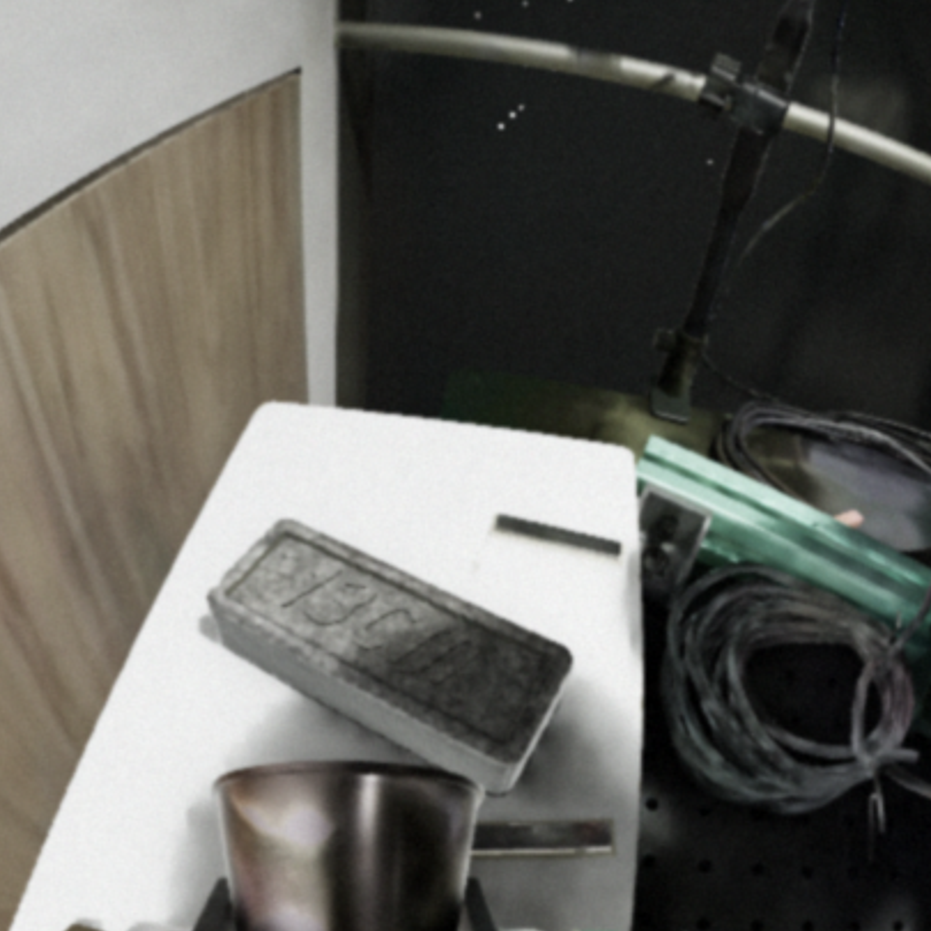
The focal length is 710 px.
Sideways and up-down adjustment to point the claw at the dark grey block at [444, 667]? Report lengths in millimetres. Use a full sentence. The end effector points straight at the dark grey block after shifting 30 mm right and 63 mm up.
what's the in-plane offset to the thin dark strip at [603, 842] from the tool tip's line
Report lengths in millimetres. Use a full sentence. The lateral and vertical move bringing the gripper in line with the thin dark strip at [603, 842] is 82 mm right and 5 mm up.
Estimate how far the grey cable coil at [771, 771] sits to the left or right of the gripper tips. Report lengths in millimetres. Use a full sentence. The lateral shift required before the jaws line up with the grey cable coil is 172 mm right.
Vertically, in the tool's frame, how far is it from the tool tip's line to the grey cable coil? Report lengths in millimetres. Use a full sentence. Measured in the wrist cam image, the grey cable coil's vertical distance from the end effector's aim line is 10 mm up.
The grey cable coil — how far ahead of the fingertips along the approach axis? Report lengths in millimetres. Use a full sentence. Looking down the gripper's axis, the fingertips are behind the grey cable coil by 69 mm.
